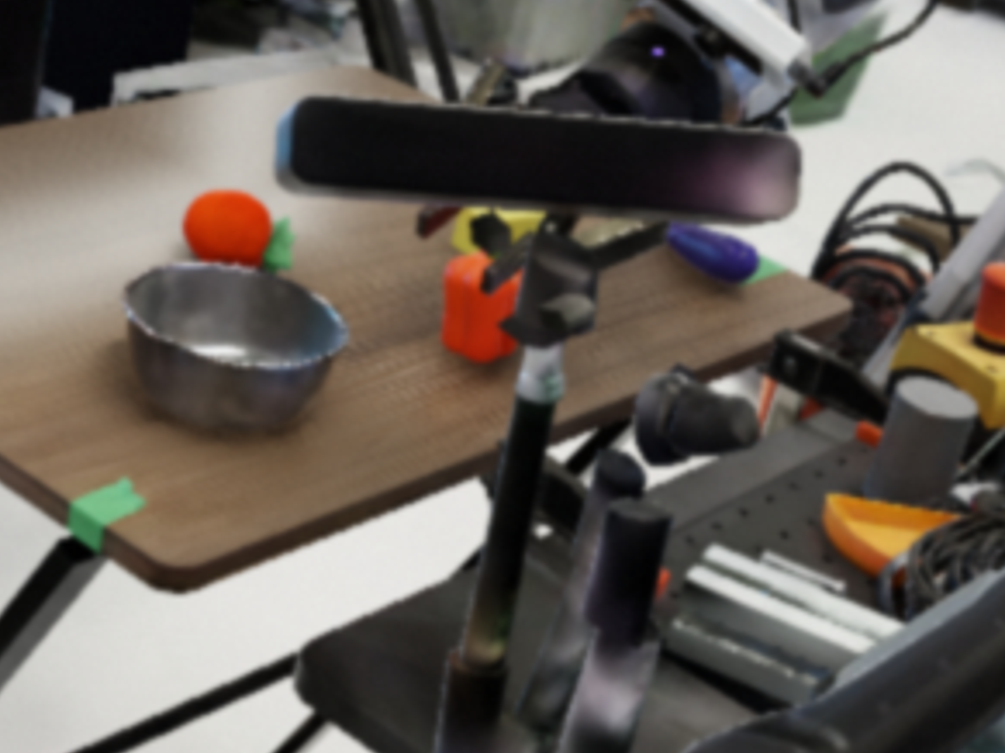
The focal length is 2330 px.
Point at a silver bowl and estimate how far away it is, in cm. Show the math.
Location: (236, 350)
Edges: (127, 347), (345, 347)
Size in the image = 345 - 127 = 218 px
Real size: about 11.1 cm
Depth = focal length * real size / size in the image = 2330 * 11.1 / 218 = 118.6 cm
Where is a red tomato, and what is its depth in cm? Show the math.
Location: (212, 215)
Edges: (183, 220), (296, 237)
Size in the image = sqrt((296 - 183)^2 + (237 - 220)^2) = 114 px
Real size: about 6.8 cm
Depth = focal length * real size / size in the image = 2330 * 6.8 / 114 = 139.0 cm
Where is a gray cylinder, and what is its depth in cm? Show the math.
Location: (910, 478)
Edges: (880, 433), (959, 458)
Size in the image = sqrt((959 - 880)^2 + (458 - 433)^2) = 83 px
Real size: about 4.2 cm
Depth = focal length * real size / size in the image = 2330 * 4.2 / 83 = 117.9 cm
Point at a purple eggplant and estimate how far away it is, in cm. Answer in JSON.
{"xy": [702, 246], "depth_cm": 149.3}
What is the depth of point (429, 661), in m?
1.03
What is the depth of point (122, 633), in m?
2.28
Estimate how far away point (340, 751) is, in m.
2.17
